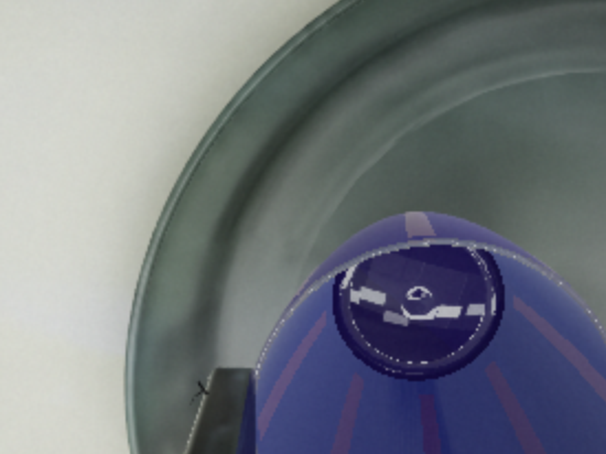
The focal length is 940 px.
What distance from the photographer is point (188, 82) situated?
26.1cm

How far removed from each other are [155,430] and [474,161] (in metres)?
0.114

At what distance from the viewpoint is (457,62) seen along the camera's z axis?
249 millimetres

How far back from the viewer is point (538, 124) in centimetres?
25.3

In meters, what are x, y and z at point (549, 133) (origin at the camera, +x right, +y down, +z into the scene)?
(0.067, -0.025, 0.253)

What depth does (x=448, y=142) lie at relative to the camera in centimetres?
25.5

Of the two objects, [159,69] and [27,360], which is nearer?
[159,69]

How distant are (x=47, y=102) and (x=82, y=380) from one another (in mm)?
83

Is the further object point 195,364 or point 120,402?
point 120,402

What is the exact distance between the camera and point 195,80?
26.1cm

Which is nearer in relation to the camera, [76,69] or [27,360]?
[76,69]

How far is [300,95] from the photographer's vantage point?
0.240 m

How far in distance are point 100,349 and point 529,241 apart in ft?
0.427

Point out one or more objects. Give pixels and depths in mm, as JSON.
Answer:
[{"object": "blue cup", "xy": [406, 380], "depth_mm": 269}]

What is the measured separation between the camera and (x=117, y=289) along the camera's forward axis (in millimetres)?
278

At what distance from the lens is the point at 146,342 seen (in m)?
0.248

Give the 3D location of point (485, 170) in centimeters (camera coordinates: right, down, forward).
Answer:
(5.0, -1.5, 25.7)

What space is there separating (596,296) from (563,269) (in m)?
0.013
